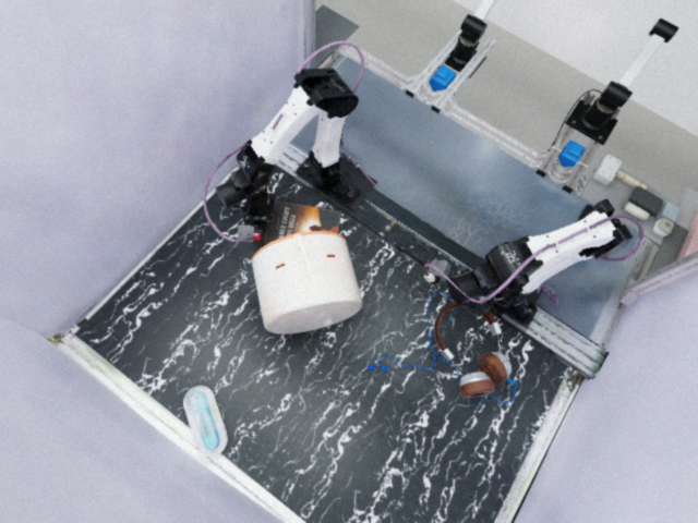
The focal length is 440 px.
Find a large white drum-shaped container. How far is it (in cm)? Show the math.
Pixel: (325, 287)
Opposite edges: (257, 293), (353, 269)
Apparent size = √((353 − 257)² + (293 − 269)²) = 99 px
Physical size ≈ 22.8 cm
Depth = focal length × physical size / apparent size = 440 × 22.8 / 99 = 101.3 cm
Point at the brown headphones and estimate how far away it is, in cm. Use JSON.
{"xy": [496, 366], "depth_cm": 98.9}
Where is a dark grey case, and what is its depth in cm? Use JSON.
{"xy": [637, 195], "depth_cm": 139.9}
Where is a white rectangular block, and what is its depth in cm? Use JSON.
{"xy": [604, 170], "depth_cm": 142.0}
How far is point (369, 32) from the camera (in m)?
2.649
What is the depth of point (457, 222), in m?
1.339
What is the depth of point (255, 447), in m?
1.059
